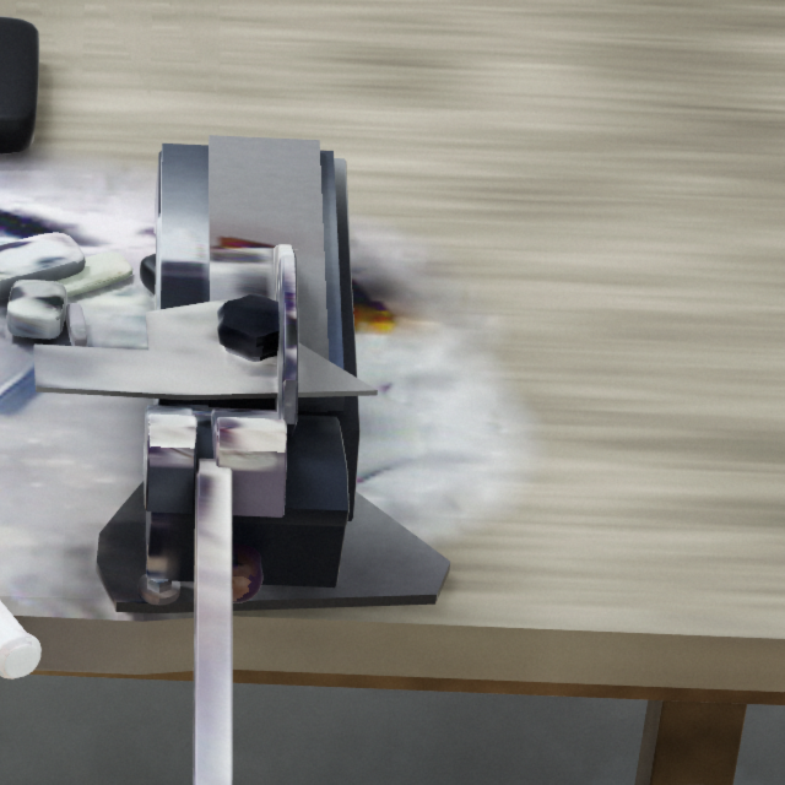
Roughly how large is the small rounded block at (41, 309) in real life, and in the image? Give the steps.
Physical span ≈ 3.8 cm
Edge pixels: (7, 305), (64, 312)
Apparent span = √((64 − 7)² + (312 − 305)²) = 57 px
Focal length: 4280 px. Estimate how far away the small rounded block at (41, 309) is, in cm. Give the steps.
Depth = focal length × physical span ÷ apparent span = 4280 × 3.8 ÷ 57 = 285.3 cm
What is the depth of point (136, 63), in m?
3.10
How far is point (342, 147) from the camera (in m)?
3.03
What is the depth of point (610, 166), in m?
3.03
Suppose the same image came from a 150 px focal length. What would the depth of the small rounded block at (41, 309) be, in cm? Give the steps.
Depth = focal length × physical span ÷ apparent span = 150 × 3.8 ÷ 57 = 10.0 cm
